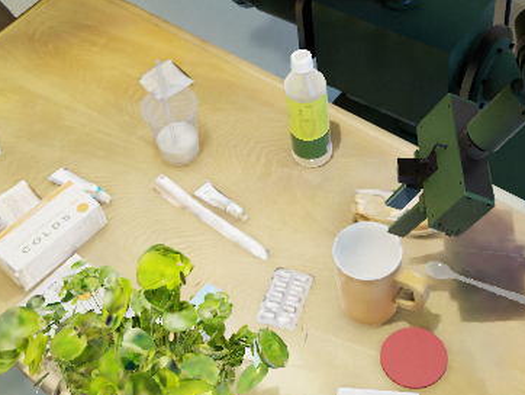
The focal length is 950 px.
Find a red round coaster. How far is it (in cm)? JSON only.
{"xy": [421, 350], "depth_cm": 124.8}
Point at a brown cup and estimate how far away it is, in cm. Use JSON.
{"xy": [366, 296], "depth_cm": 121.9}
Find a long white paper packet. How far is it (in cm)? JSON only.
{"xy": [228, 230], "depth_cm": 141.1}
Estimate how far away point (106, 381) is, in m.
1.010
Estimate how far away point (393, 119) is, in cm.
212.4
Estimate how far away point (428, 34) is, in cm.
155.6
